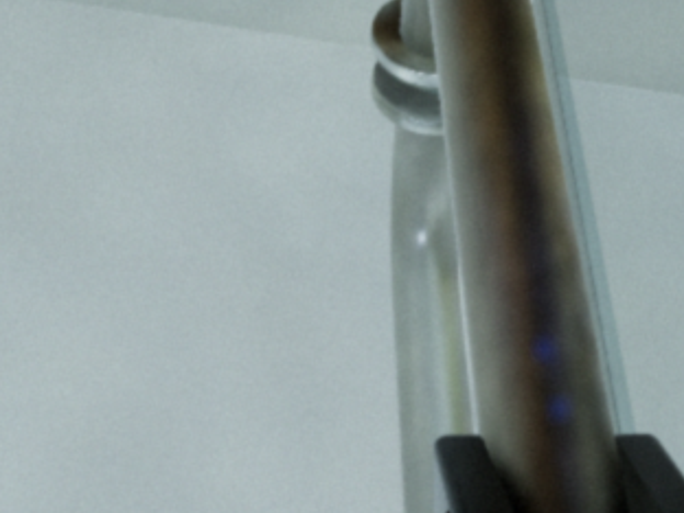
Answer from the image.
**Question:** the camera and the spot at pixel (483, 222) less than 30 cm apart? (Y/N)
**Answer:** Y

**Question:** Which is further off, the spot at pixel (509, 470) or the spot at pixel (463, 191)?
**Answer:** The spot at pixel (463, 191)

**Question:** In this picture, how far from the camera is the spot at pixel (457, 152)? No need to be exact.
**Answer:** 19 cm

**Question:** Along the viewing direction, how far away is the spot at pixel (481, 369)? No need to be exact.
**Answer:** 17 cm

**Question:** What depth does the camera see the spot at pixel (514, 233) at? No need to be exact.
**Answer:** 18 cm

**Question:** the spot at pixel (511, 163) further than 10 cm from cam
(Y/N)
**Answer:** Y

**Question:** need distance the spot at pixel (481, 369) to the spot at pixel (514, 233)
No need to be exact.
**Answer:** 2 cm

